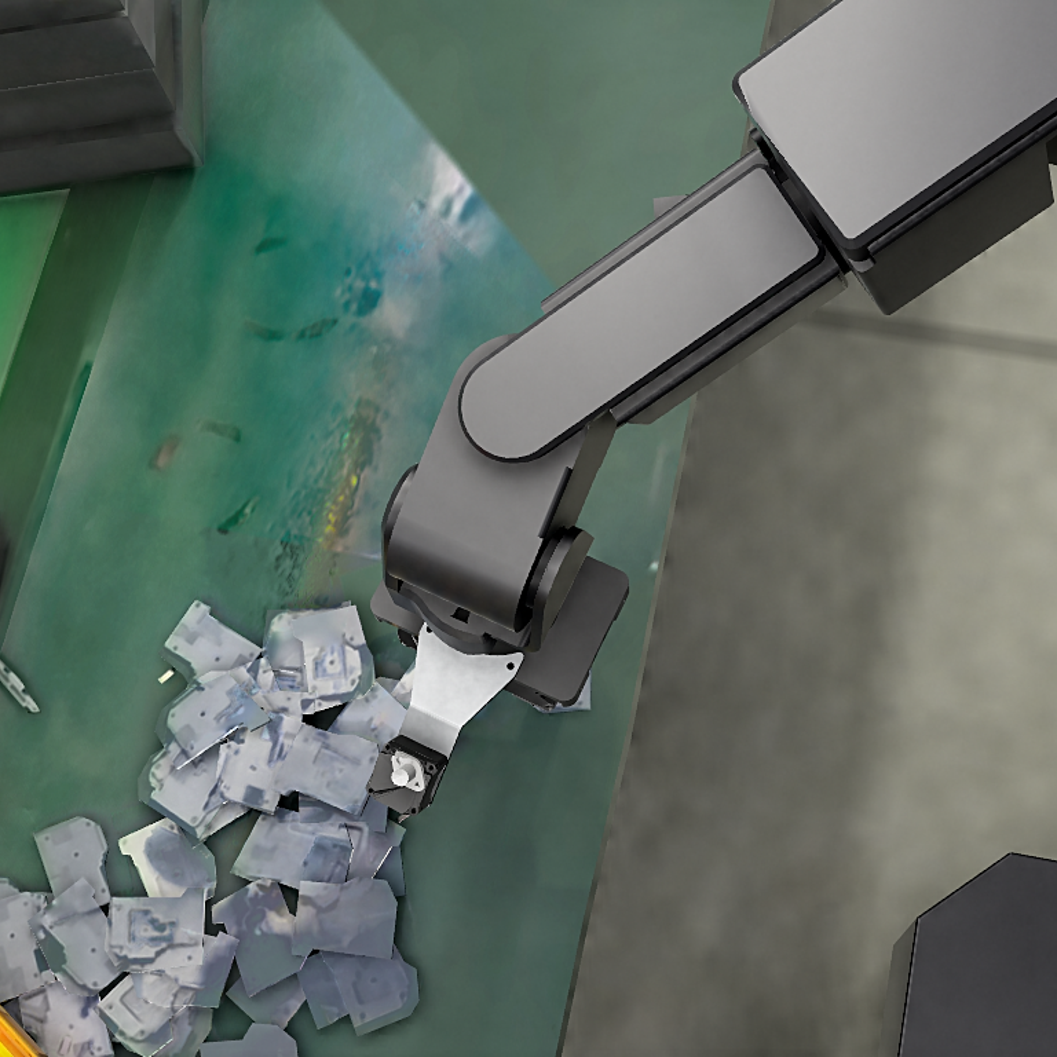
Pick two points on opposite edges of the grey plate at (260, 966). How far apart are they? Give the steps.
Physical size ≈ 5.1 cm
Edges: (239, 890), (283, 979)
Size in the image = √((283 - 239)² + (979 - 890)²) = 99 px
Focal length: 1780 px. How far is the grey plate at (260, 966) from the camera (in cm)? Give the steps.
Depth = focal length · physical size / size in the image = 1780 · 5.1 / 99 = 91.7 cm
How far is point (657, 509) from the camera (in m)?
0.948
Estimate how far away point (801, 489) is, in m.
1.716
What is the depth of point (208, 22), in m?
1.076
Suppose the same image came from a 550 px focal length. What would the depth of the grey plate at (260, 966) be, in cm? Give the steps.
Depth = focal length · physical size / size in the image = 550 · 5.1 / 99 = 28.3 cm
